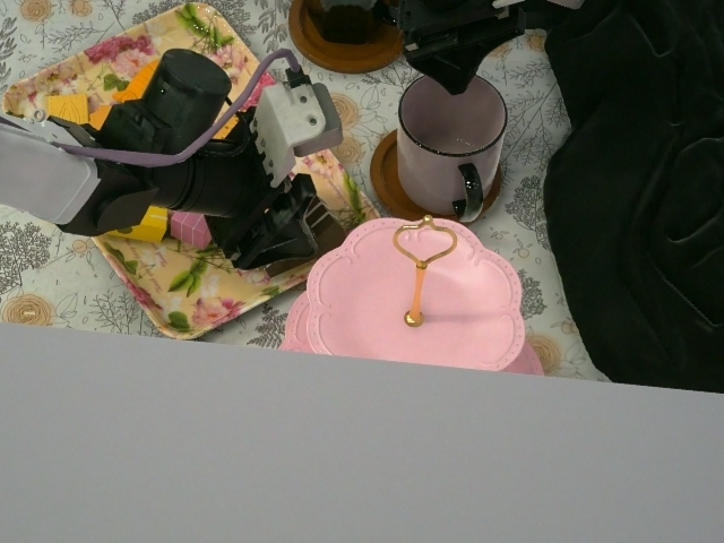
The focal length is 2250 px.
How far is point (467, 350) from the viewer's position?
1578 mm

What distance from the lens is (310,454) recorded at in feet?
2.530

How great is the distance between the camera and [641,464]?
757mm

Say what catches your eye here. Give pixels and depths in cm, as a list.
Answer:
- mauve mug (457, 126): 190.7 cm

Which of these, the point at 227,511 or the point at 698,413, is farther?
the point at 227,511

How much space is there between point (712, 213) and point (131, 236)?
1.560ft

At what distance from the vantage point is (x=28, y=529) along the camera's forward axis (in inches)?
33.06

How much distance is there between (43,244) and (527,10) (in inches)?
18.82

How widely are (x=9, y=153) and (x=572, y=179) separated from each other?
1.825 feet

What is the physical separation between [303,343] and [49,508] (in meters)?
0.853

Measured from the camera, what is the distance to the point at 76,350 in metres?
0.726

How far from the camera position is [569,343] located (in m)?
1.827

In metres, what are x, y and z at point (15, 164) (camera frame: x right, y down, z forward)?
(-0.233, -0.072, 1.513)

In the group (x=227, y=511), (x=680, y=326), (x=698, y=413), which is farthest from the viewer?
(x=680, y=326)

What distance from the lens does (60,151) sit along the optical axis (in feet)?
5.111

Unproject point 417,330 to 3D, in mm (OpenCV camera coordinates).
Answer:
(39, 42, 1587)

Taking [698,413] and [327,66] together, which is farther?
[327,66]

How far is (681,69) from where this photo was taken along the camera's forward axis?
1923 mm
